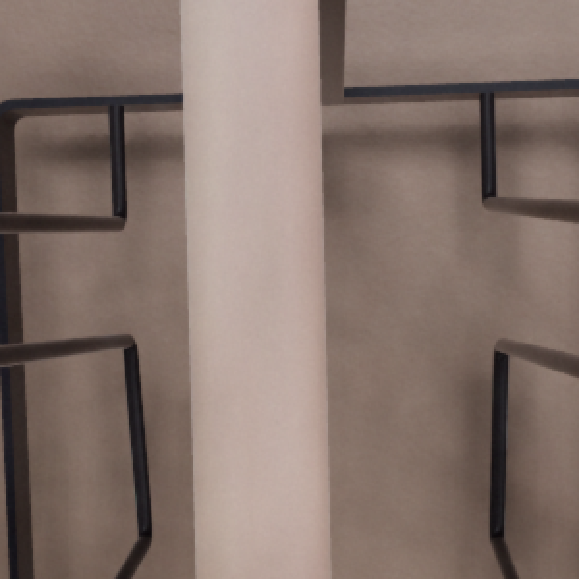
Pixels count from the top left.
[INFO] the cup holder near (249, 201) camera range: 139 mm.
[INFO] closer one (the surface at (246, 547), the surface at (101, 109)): The surface at (246, 547).
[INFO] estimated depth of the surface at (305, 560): 141 mm.
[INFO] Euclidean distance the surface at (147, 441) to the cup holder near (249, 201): 206 mm.
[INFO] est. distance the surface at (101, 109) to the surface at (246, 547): 189 mm.
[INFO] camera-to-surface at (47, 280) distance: 340 mm.
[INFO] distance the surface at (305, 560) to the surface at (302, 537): 2 mm.
